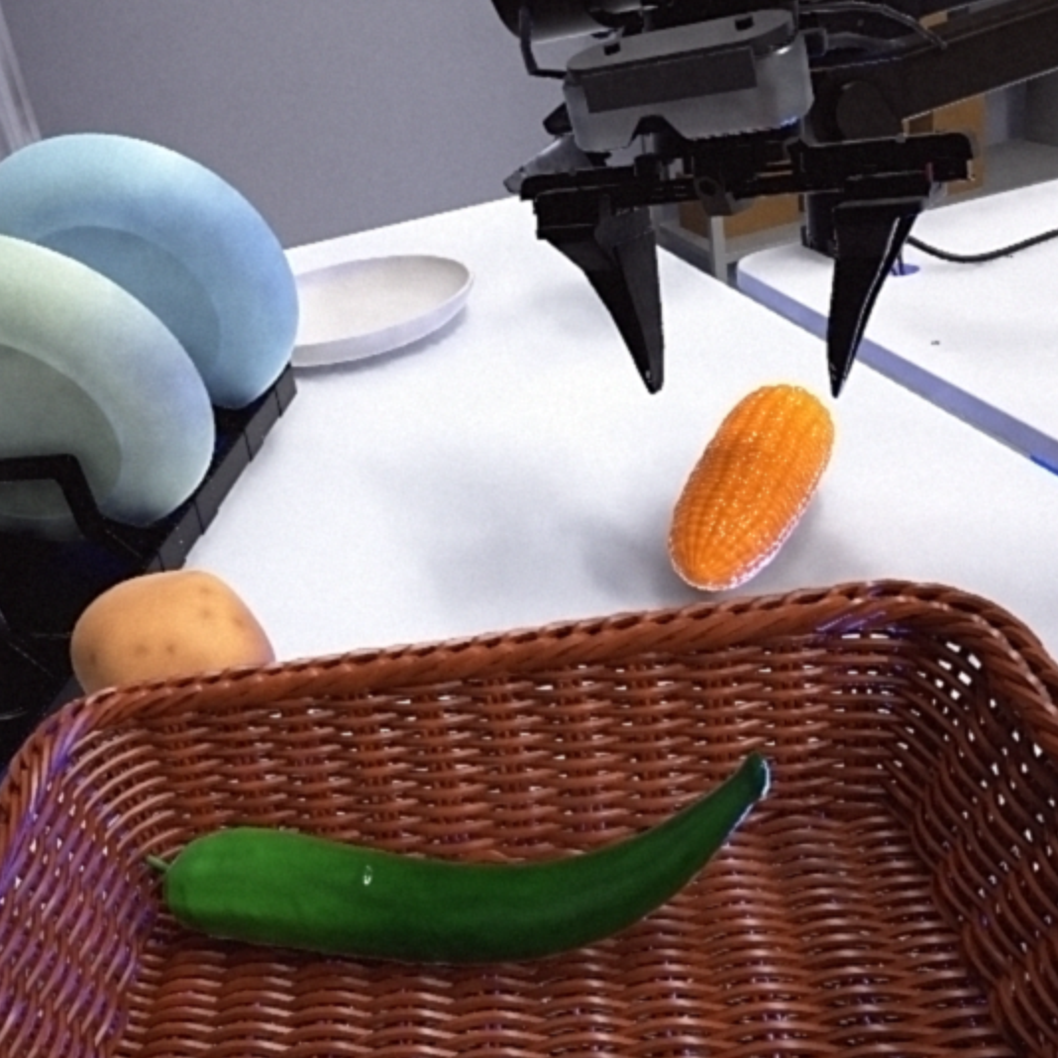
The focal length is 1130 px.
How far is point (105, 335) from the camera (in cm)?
48.7
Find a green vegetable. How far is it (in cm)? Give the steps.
Pixel: (587, 890)
Opposite edges: (180, 924), (722, 844)
Apparent span = sqrt((722 - 180)^2 + (924 - 844)^2) = 548 px
Real span ≈ 14.9 cm
Depth = focal length * real span / apparent span = 1130 * 14.9 / 548 = 30.7 cm
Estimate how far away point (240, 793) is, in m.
0.359
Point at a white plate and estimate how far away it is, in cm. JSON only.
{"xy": [385, 306], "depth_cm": 88.7}
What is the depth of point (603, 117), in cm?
39.1
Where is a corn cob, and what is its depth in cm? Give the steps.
Pixel: (745, 504)
Opposite edges: (699, 458), (800, 516)
Apparent span = sqrt((800 - 699)^2 + (516 - 458)^2) = 116 px
Real span ≈ 4.7 cm
Depth = focal length * real span / apparent span = 1130 * 4.7 / 116 = 45.8 cm
